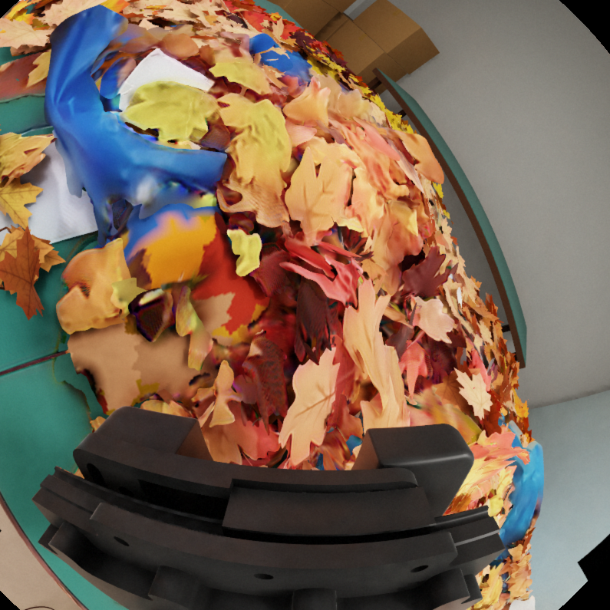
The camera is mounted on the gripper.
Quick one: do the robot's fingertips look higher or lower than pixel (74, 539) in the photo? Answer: Higher.
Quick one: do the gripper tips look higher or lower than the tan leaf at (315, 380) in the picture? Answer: Lower.
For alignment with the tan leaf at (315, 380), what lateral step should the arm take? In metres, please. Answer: Right by 0.016 meters.
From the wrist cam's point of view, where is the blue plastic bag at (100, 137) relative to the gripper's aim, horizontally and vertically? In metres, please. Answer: Left by 0.146 meters, up by 0.210 meters.
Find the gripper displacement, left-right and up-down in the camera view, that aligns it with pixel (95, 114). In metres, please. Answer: Left by 0.155 meters, up by 0.233 meters.
